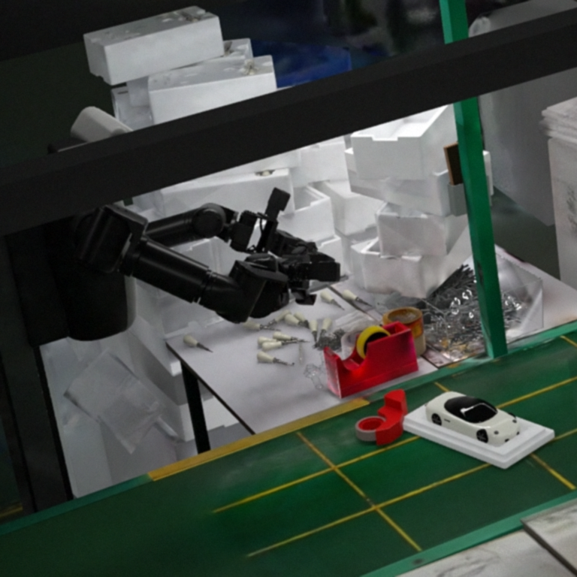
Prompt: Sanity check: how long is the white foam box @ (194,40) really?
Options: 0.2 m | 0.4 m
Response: 0.4 m

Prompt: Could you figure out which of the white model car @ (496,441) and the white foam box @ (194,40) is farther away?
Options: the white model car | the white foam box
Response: the white foam box

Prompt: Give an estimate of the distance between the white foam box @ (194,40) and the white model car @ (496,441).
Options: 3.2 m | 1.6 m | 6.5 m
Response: 1.6 m

